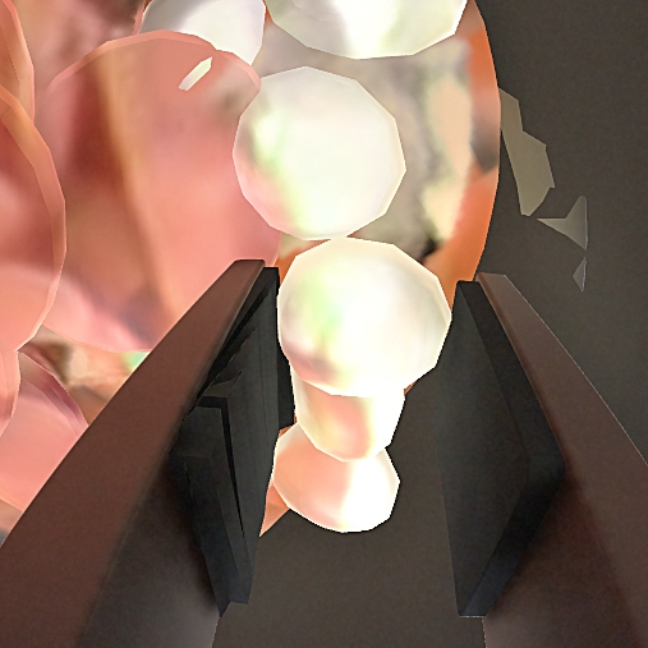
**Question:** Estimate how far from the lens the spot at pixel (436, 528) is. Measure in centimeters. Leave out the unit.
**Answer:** 9.8

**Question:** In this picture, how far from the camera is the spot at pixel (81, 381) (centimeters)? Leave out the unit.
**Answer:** 7.6

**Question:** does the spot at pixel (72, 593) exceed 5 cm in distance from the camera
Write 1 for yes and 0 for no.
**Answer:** 0

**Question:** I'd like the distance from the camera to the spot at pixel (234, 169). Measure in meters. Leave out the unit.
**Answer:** 0.055

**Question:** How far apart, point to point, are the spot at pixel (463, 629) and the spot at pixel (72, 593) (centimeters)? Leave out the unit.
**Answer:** 8.9

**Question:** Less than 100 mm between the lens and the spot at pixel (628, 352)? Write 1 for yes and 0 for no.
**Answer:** 1

